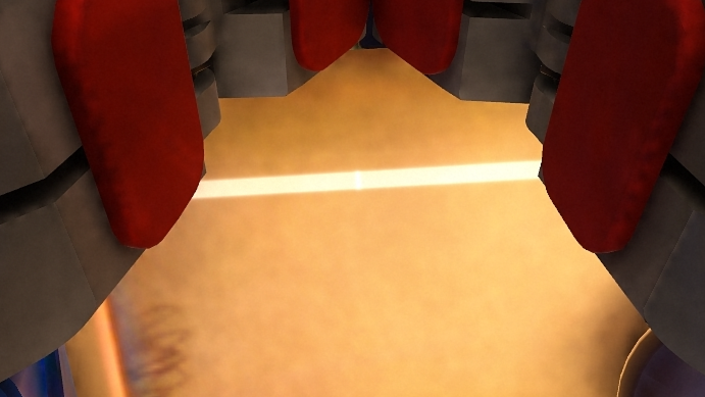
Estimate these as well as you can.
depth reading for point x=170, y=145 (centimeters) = 7
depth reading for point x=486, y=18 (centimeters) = 9
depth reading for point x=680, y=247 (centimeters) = 5
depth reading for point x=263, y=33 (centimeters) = 10
